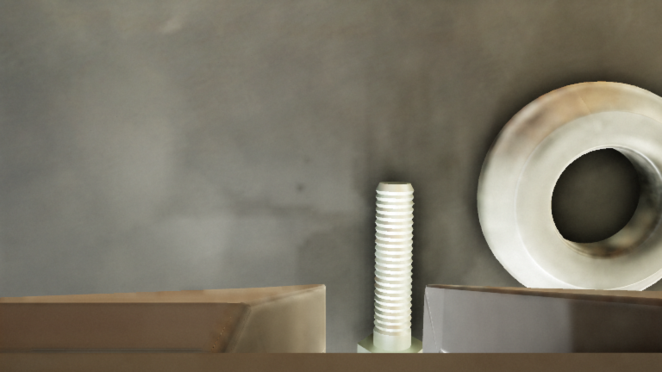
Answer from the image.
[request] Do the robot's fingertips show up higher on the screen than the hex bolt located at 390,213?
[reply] no
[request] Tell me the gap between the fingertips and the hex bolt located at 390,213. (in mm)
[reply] 28
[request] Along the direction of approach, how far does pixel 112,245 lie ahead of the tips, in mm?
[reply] 33
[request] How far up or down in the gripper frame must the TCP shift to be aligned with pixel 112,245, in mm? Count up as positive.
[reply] 3
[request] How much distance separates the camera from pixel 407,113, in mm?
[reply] 128
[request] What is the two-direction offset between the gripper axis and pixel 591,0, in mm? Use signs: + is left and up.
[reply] (-48, 59)
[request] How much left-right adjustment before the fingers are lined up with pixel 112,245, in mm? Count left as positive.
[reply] 59
